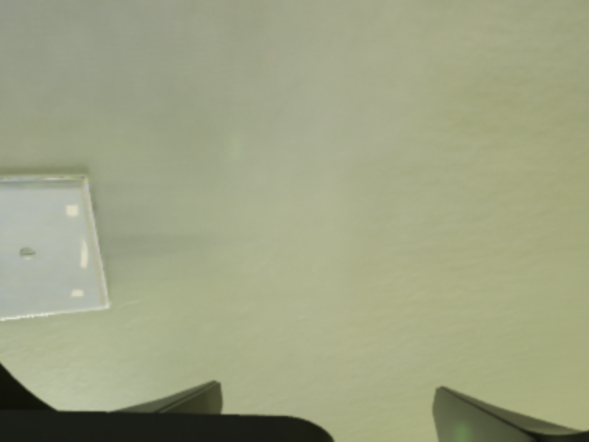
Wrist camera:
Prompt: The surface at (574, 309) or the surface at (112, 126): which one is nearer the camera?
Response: surface at (112, 126)

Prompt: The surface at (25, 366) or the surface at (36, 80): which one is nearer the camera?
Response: surface at (36, 80)

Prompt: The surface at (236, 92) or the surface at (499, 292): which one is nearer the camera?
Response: surface at (236, 92)

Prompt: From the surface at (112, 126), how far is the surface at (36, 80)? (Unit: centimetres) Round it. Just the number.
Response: 3

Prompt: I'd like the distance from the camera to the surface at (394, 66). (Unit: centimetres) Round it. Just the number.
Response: 23

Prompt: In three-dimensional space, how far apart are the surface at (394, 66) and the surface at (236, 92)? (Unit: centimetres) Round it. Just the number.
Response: 8

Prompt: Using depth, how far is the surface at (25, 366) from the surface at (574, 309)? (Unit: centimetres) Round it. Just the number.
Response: 41

